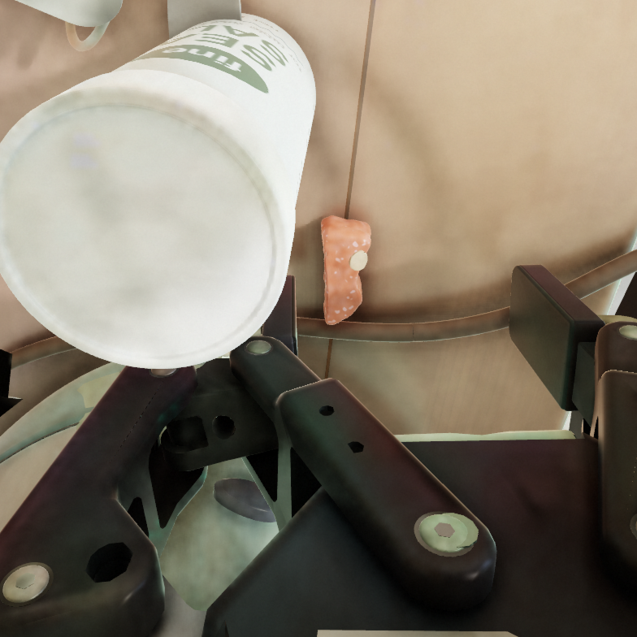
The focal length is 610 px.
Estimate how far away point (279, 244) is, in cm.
8.0
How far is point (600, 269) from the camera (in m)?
0.172
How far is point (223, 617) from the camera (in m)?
0.068
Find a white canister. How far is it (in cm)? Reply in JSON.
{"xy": [181, 184], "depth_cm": 7.7}
